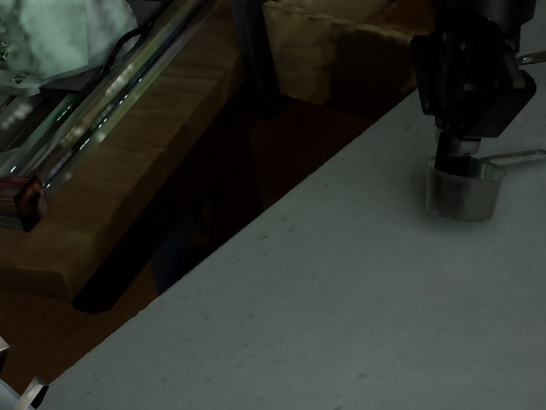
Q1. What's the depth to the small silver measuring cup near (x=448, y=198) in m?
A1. 1.13 m

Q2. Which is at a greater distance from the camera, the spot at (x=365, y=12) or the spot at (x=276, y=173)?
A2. the spot at (x=276, y=173)

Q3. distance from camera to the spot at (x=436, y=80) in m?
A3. 1.12 m

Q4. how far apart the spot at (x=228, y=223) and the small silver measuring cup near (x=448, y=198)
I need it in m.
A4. 0.61 m

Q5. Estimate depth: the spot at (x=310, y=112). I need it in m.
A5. 3.08 m

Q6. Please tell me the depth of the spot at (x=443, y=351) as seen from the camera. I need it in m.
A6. 1.05 m

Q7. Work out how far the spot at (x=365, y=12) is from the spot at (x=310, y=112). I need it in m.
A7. 1.34 m

